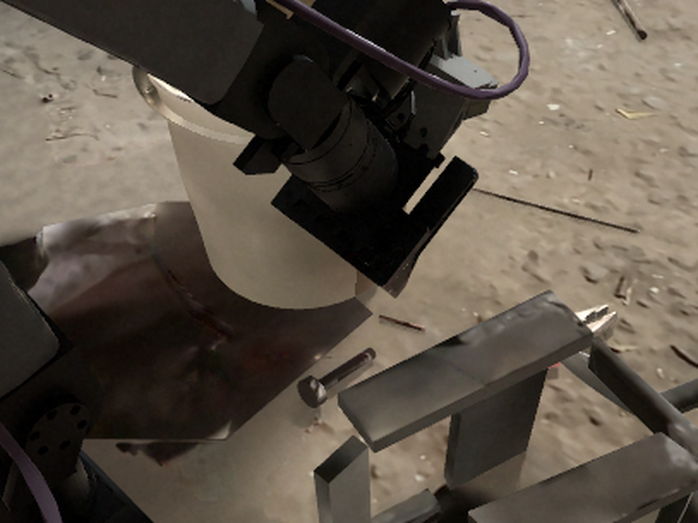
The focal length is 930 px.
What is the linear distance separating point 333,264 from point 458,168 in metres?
0.253

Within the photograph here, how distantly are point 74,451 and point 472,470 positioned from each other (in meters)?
0.361

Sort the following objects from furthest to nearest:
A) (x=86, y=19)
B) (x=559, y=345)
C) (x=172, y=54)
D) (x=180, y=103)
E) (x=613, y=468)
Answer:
(x=180, y=103)
(x=559, y=345)
(x=613, y=468)
(x=172, y=54)
(x=86, y=19)

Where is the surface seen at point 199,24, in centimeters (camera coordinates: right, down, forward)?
(-6.6, -10.5, 41.1)

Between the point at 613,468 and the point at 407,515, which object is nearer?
the point at 613,468

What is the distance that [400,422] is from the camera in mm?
562

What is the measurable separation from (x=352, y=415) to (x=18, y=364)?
0.210 m

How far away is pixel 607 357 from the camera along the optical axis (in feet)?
1.969

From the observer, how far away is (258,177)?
0.752 meters

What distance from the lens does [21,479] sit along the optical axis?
0.472 m

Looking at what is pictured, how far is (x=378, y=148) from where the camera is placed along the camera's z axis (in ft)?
1.870

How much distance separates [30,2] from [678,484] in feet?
1.401

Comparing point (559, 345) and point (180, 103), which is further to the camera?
point (180, 103)

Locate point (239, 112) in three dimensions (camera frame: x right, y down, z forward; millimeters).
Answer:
(-53, -73, 451)

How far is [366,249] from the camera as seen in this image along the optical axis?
23.89 inches

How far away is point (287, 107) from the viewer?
0.464 m

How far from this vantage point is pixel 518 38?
0.564m
